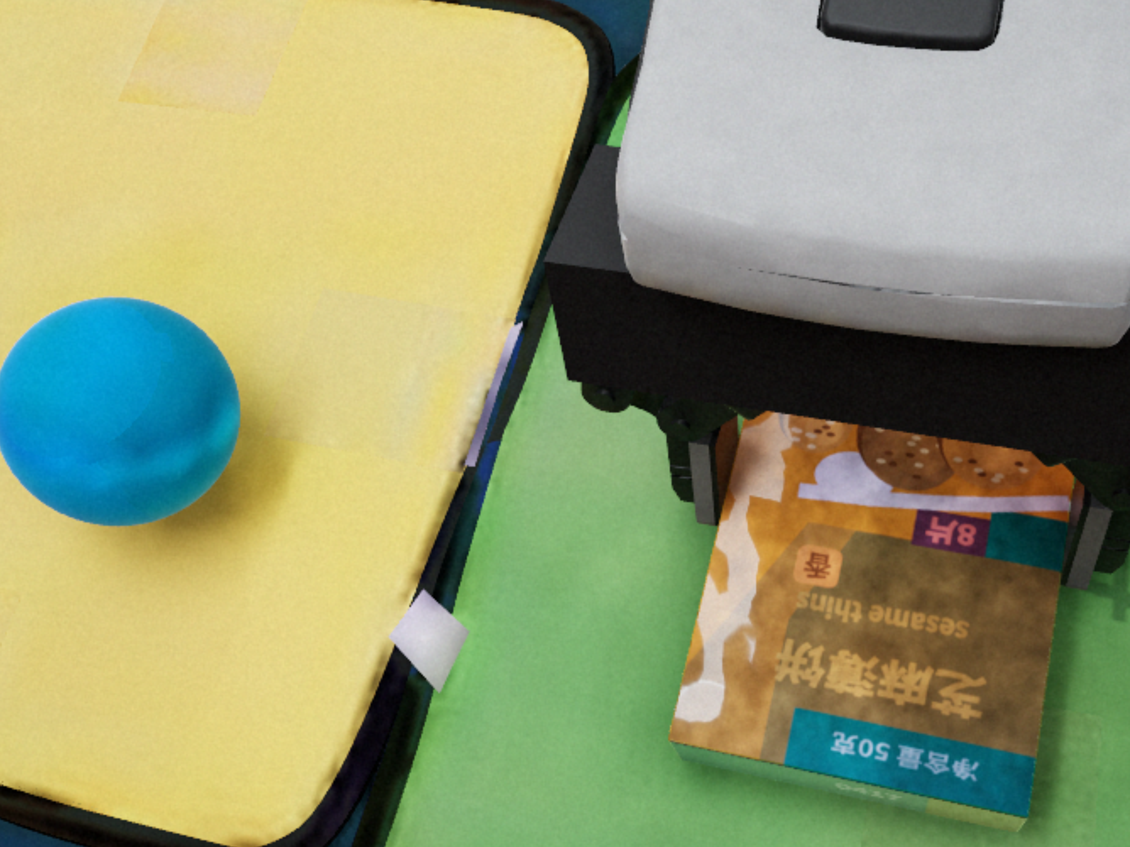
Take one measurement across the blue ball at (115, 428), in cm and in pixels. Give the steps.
True size ≈ 6.1 cm
Edge pixels: (115, 297), (115, 525)
Size in the image = 525 - 297 = 228 px
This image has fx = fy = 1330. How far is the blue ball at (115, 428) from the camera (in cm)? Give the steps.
Depth = focal length * true size / size in the image = 1330 * 6.1 / 228 = 35.6 cm
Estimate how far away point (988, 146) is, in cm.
15.2
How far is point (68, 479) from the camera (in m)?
0.343
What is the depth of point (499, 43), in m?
0.446
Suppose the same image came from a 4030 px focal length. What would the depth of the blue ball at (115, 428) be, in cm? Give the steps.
Depth = focal length * true size / size in the image = 4030 * 6.1 / 228 = 107.8 cm
